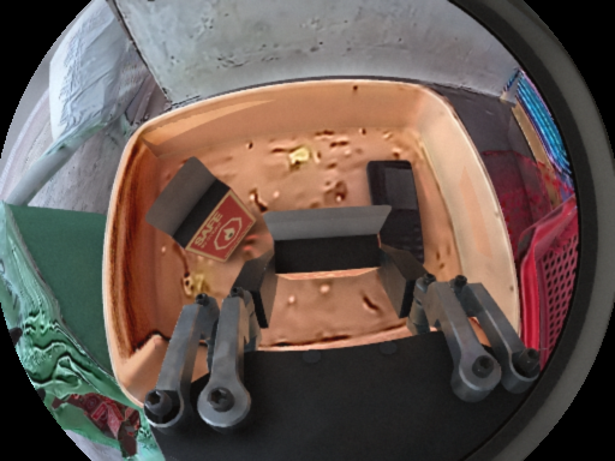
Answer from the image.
the open red box at [187, 199] range from camera: 14 centimetres
the pale sack at [111, 88] range from camera: 36 centimetres
pixel [199, 210] range from camera: 15 centimetres
pixel [111, 211] range from camera: 18 centimetres
pixel [148, 263] range from camera: 21 centimetres
